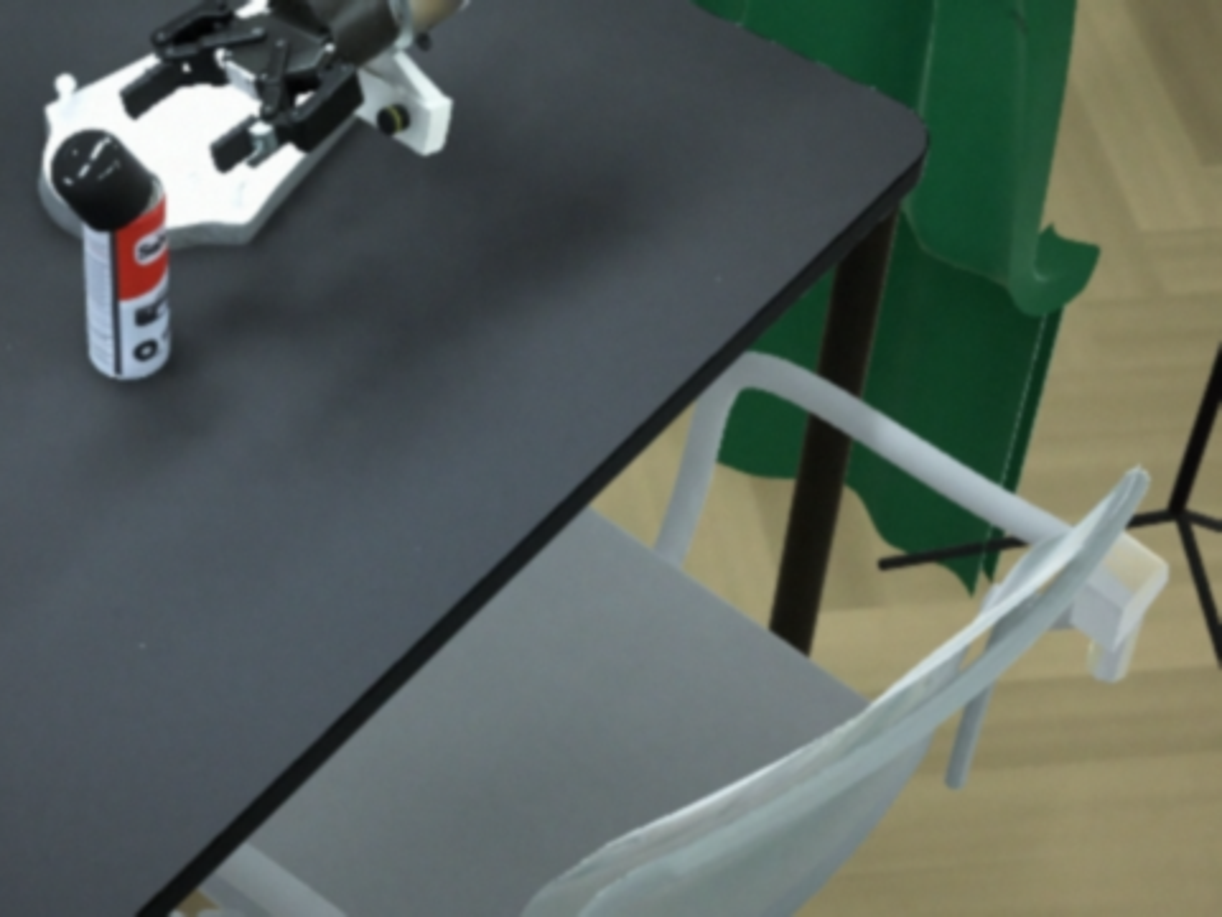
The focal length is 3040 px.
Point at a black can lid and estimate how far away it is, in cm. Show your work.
Location: (126, 189)
Edges: (63, 142), (137, 216)
Size in pixels = √((137 - 63)² + (216 - 142)²) = 105 px
Real size ≈ 6.4 cm
Depth = focal length · real size / size in pixels = 3040 · 6.4 / 105 = 185.3 cm
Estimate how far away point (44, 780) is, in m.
1.754
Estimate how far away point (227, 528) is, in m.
1.900
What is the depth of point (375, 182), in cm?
214.1
